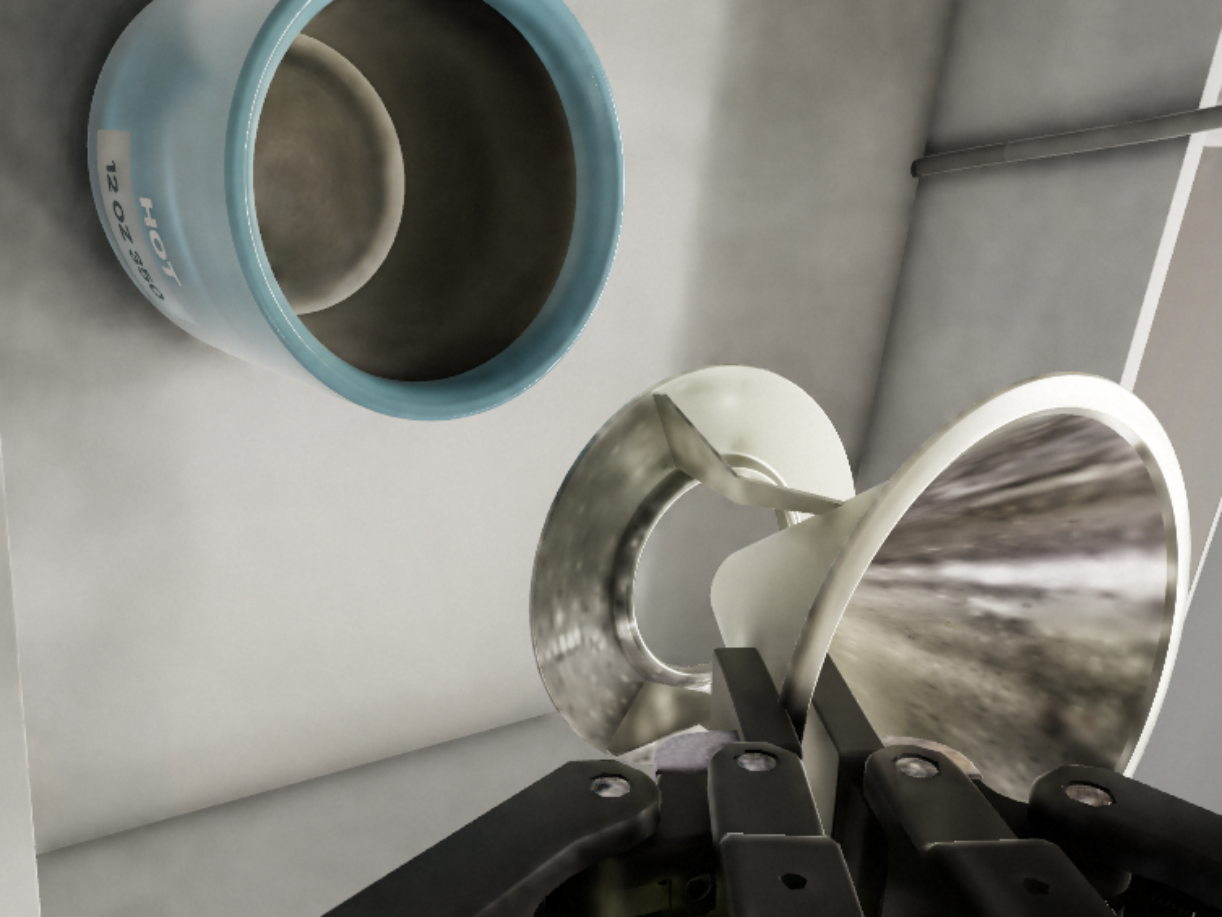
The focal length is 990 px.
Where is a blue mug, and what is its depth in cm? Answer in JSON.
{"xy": [427, 262], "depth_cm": 23.9}
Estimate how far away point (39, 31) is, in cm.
20.2
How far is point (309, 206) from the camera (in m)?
0.24
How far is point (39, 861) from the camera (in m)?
0.26
